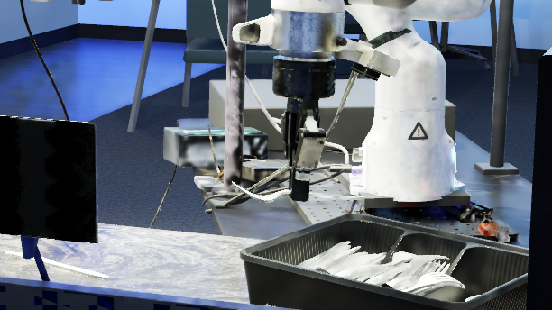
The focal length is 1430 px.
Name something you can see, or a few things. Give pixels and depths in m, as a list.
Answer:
- plastic fork (427, 278): 1.623 m
- white fork (262, 198): 1.708 m

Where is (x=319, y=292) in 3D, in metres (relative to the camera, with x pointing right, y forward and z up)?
(0.048, 1.568, -0.151)

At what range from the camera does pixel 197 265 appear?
1.82m

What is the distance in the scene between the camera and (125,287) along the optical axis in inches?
68.01

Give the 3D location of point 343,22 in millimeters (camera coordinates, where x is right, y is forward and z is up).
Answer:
(79, 1672, 155)

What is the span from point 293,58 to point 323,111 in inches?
44.97

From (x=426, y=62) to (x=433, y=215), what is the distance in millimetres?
254

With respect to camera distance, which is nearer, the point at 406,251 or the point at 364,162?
the point at 406,251

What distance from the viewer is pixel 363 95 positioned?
296.5 centimetres

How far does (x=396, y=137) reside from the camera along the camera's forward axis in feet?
7.30

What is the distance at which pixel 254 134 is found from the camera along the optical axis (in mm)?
2690

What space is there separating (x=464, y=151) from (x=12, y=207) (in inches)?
64.92

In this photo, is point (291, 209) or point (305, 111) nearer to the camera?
point (305, 111)

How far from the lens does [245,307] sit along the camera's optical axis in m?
1.32

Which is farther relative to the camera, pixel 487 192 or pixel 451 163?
pixel 487 192

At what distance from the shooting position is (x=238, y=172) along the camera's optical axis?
2454 mm

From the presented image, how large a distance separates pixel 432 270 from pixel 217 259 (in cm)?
31.6

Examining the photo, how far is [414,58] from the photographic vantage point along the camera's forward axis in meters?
2.20
